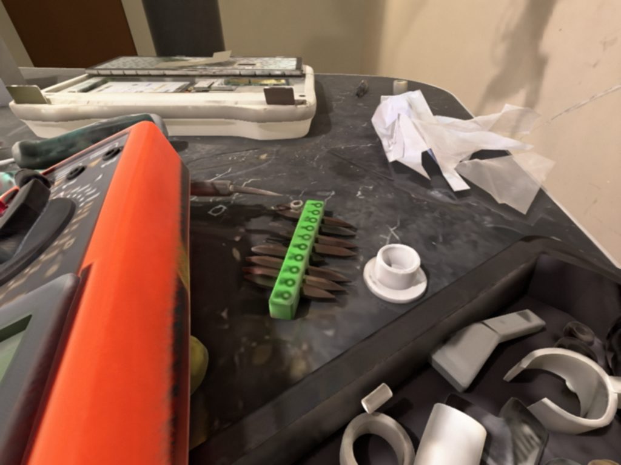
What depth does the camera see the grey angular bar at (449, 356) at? Around 4.6 inches.
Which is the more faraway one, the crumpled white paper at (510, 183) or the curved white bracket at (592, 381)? Looks like the crumpled white paper.
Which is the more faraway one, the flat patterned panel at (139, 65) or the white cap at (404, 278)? Farther: the flat patterned panel
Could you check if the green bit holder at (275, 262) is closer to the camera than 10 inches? yes
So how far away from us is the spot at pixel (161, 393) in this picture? Estimated at 2.8 inches.
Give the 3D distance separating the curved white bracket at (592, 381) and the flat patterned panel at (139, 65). Estimated: 19.3 inches.
